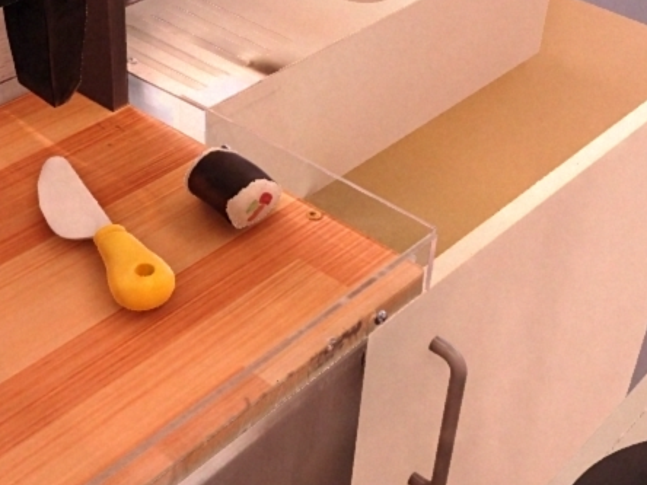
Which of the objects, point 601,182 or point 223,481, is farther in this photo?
point 601,182

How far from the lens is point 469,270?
68.2 centimetres

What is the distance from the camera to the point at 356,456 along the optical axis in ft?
2.216

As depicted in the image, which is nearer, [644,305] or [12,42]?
[12,42]

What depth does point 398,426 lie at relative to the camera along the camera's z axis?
0.704m

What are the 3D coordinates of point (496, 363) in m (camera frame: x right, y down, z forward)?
(0.115, 0.080, 0.788)

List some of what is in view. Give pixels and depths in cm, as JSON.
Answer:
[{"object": "toy knife", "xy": [76, 209], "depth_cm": 54.6}]

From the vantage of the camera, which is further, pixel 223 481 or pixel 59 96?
pixel 223 481

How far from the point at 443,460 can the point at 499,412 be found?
0.125 metres

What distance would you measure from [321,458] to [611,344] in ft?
1.511

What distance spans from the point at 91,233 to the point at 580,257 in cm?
40.9

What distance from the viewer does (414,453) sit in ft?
2.445

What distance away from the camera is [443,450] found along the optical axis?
72.0 centimetres

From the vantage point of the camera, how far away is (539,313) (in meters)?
0.811

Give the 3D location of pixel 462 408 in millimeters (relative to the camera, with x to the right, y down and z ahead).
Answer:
(91, 109, 777)

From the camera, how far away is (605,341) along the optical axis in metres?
0.967

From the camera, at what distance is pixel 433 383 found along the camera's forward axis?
2.353 ft

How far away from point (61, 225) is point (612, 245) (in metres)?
0.470
